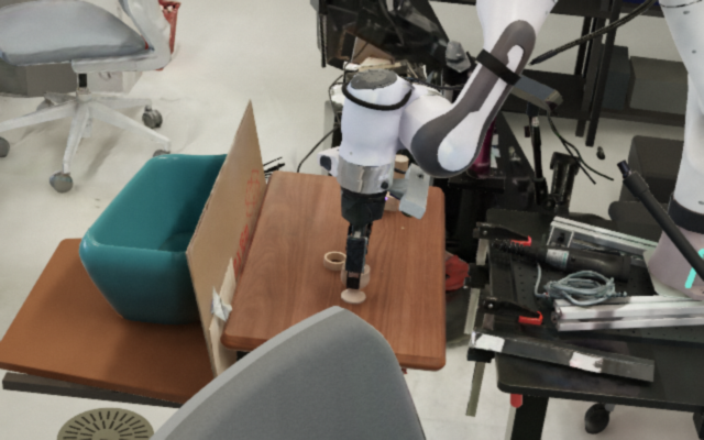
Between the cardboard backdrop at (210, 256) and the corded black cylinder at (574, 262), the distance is 0.7 meters.
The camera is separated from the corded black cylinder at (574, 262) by 2.0 meters.
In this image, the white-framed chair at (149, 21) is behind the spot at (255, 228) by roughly 1.5 meters.
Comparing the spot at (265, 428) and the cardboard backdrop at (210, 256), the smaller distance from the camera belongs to the spot at (265, 428).
